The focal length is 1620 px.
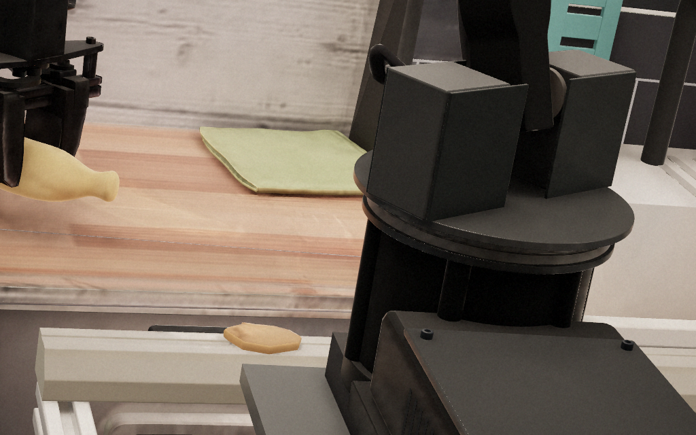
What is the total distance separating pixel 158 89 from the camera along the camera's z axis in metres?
1.022

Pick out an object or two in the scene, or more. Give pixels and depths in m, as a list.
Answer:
- green cloth [285, 155]: 1.003 m

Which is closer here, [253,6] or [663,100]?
[253,6]

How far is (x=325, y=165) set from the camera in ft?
3.274

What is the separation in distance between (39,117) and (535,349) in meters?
0.370

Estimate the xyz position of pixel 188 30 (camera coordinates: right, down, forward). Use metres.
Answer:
(-0.100, -0.117, 1.013)

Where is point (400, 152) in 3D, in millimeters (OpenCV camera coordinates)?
(18, -23, 563)

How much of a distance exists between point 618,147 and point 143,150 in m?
0.425

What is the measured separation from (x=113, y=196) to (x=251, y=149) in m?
0.199

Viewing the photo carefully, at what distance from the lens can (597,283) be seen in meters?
1.065

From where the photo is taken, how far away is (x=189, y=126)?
1038 mm

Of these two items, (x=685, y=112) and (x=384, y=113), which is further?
(x=685, y=112)

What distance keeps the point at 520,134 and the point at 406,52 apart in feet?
1.296

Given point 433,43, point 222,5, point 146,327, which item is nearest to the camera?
point 146,327

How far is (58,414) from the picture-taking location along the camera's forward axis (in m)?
0.655

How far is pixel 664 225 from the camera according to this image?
106.2 cm

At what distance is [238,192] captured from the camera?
3.093 ft

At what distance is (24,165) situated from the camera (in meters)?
0.812
